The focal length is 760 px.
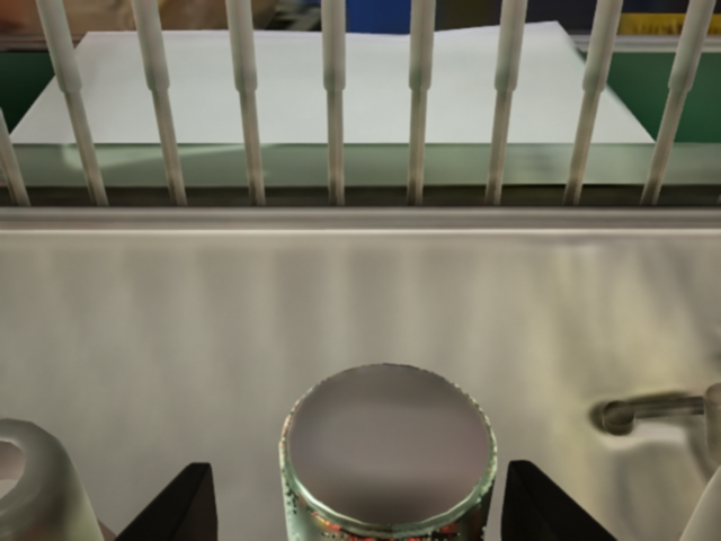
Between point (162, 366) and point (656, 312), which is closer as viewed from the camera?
point (162, 366)

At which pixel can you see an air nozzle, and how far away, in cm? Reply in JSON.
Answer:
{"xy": [620, 410], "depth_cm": 35.2}

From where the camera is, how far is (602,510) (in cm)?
32.3

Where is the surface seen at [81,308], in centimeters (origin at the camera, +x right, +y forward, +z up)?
(-15.6, 42.6, -2.1)

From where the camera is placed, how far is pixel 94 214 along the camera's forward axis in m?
0.48

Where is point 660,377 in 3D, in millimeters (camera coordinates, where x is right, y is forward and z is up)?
(152, 386, -54)

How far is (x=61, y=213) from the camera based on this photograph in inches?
19.00

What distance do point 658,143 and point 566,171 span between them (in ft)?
0.28

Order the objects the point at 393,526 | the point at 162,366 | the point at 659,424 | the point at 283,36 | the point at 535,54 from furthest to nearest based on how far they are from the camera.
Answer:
1. the point at 283,36
2. the point at 535,54
3. the point at 162,366
4. the point at 659,424
5. the point at 393,526

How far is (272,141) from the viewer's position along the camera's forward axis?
27.96 inches

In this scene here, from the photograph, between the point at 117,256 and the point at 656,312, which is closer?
the point at 656,312

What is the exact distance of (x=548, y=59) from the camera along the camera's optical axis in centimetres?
83.9

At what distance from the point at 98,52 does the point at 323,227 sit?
1.673ft

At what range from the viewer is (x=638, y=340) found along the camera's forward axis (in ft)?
1.33

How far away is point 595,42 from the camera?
0.43 m

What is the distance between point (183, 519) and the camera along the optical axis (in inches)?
3.45

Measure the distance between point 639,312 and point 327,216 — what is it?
0.643 feet

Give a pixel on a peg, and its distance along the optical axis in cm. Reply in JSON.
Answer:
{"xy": [426, 15], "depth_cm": 41.7}

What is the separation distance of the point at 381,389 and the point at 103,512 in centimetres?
26.8
